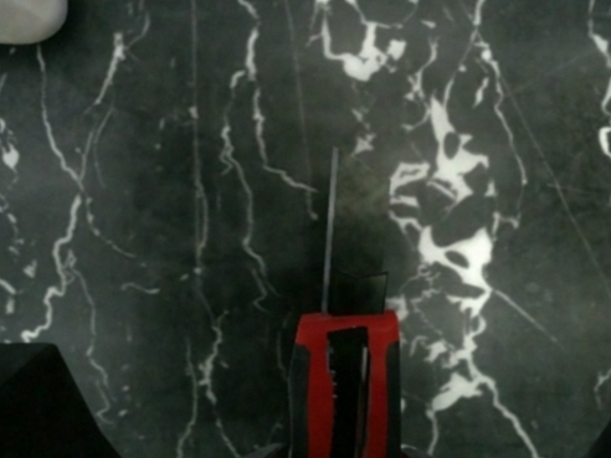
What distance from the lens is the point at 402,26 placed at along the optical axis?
0.455 feet

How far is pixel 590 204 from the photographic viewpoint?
13.8 centimetres

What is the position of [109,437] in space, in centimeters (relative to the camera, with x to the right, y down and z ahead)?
(-7.2, 7.7, 15.6)

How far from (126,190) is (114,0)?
0.071m

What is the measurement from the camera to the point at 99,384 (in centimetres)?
15.5

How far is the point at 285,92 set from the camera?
0.470ft

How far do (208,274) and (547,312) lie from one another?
0.129m

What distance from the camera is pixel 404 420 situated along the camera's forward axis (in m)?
0.148

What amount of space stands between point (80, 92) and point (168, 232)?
6.2 centimetres

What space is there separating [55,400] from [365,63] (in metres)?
0.139

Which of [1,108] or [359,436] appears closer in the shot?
[359,436]

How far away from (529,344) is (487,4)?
0.428 feet

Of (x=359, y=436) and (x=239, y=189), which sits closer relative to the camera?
(x=359, y=436)

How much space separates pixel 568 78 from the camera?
0.136 metres

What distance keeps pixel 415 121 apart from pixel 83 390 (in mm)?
160

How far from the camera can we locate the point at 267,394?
0.495 ft

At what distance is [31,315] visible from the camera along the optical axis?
155 millimetres

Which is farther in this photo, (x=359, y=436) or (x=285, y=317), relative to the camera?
(x=285, y=317)

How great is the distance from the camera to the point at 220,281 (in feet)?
0.490

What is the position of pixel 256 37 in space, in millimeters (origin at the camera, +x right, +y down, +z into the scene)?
(-18, -72, 143)

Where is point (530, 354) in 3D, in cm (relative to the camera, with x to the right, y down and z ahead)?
(8.6, 4.8, 14.4)
